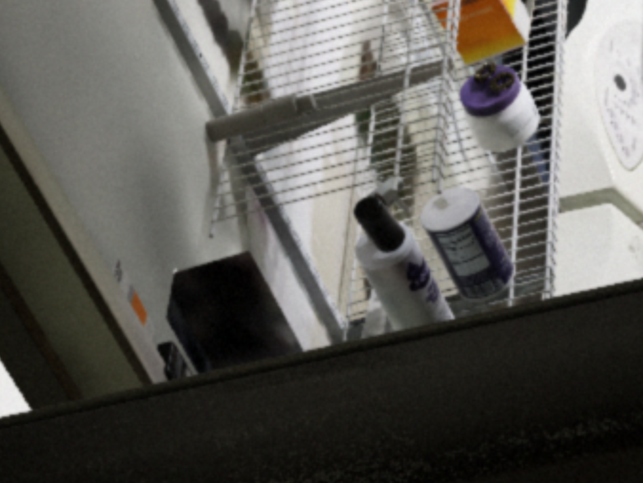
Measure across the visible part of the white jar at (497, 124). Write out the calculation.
Actual span ≈ 10.0 cm
Edges: (473, 137), (536, 106)
Span in pixels = √((536 − 473)² + (137 − 106)²) = 70 px
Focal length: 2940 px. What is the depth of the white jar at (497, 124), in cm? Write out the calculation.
Depth = focal length × actual span / span in pixels = 2940 × 10.0 / 70 = 420.0 cm
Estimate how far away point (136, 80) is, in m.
3.623
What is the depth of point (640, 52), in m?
4.706
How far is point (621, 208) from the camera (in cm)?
448.2
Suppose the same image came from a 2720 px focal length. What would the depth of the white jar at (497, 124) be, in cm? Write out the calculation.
Depth = focal length × actual span / span in pixels = 2720 × 10.0 / 70 = 388.6 cm
